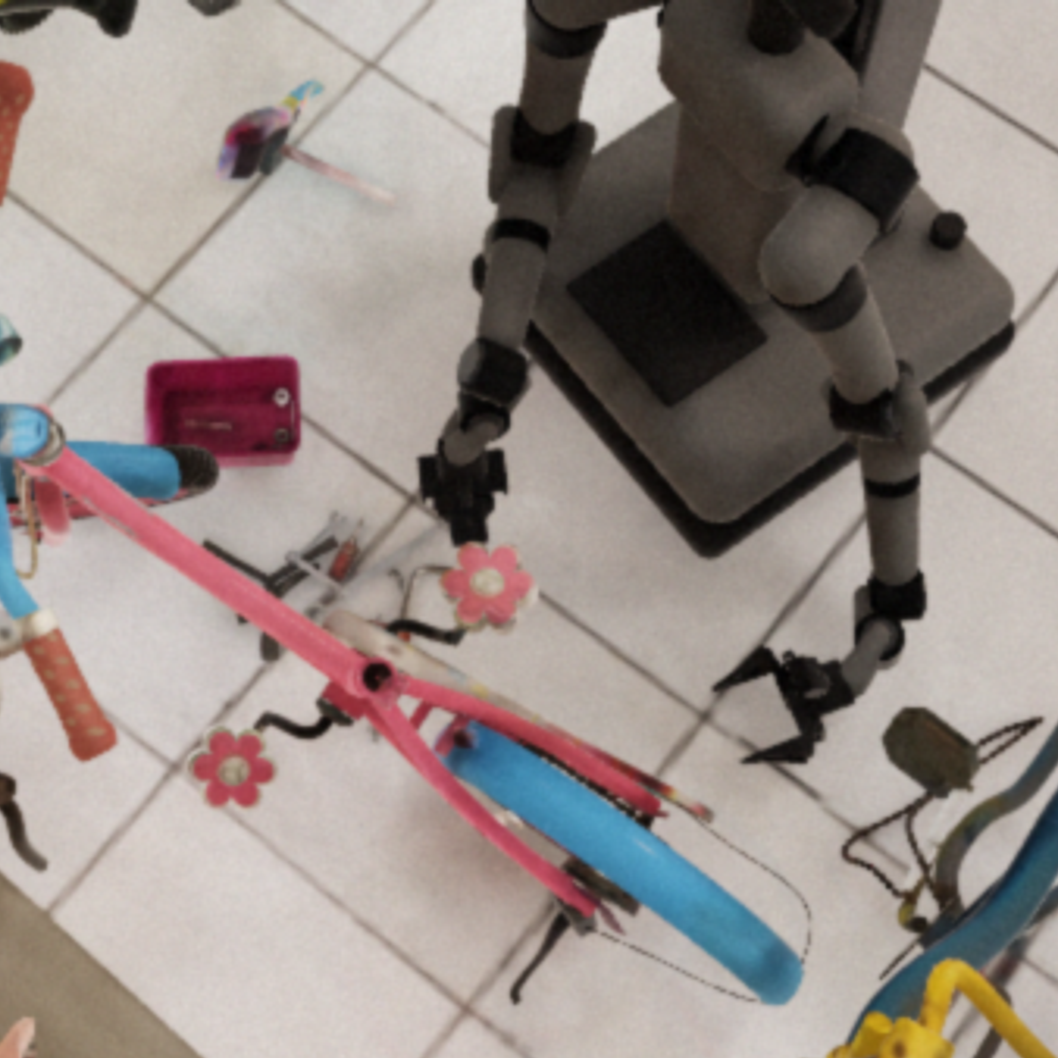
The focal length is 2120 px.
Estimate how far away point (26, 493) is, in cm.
210.7
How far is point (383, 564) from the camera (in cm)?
259.6
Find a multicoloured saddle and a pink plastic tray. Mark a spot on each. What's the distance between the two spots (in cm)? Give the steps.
Multicoloured saddle: pixel (267, 129), depth: about 269.4 cm
Pink plastic tray: pixel (233, 386), depth: about 268.2 cm
Offset in the image plane: about 33.0 cm
Depth offset = 269.4 - 268.2 = 1.2 cm
Distance = sqrt(offset in the image plane^2 + depth offset^2) = sqrt(33.0^2 + 1.2^2) = 33.0 cm
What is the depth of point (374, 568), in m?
2.595
